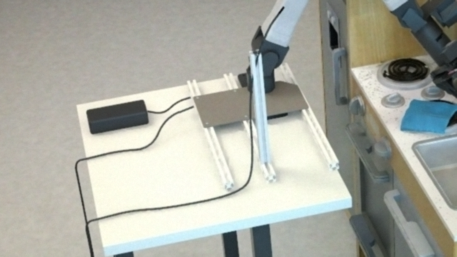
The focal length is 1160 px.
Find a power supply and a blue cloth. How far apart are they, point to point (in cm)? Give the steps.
Power supply: pixel (122, 111), depth ≈ 252.6 cm
Blue cloth: pixel (420, 110), depth ≈ 256.1 cm
Gap across the image ≈ 65.5 cm
Depth gap = 256.1 - 252.6 = 3.5 cm
Distance = √(gap across the image² + depth gap²) = √(65.5² + 3.5²) = 65.6 cm
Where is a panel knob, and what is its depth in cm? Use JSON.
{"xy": [382, 145], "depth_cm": 260.1}
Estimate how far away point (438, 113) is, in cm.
255.1
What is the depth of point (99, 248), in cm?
328.0
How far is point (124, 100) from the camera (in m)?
2.630
